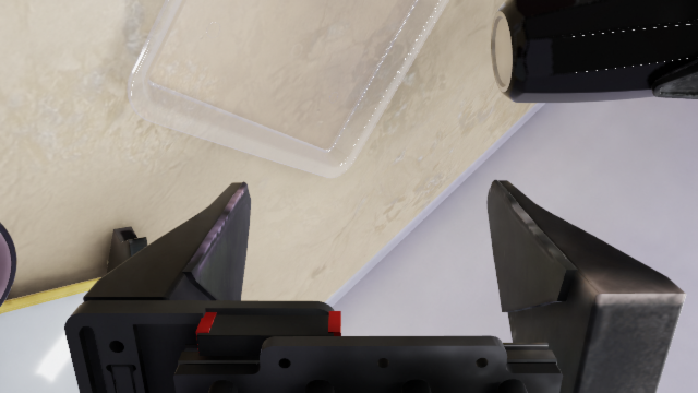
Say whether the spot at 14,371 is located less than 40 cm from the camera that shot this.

Yes.

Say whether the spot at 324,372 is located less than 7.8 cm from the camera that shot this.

No.

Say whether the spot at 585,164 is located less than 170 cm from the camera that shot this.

Yes.

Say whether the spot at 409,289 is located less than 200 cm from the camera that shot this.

Yes.

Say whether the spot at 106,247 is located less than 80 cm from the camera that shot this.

Yes.

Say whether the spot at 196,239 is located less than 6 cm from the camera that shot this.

No.

